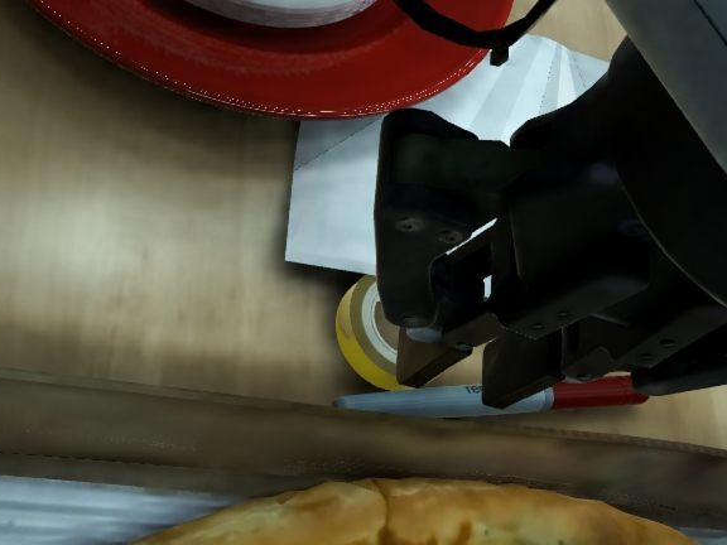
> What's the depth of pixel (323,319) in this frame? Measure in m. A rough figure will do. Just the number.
0.33
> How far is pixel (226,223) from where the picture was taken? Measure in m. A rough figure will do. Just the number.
0.33
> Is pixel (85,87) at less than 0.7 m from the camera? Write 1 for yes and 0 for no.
1
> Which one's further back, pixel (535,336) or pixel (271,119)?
pixel (271,119)
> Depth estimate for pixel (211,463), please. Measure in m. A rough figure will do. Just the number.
0.28
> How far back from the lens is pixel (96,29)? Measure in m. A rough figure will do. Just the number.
0.31
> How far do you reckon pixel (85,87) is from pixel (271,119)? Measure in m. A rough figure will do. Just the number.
0.07
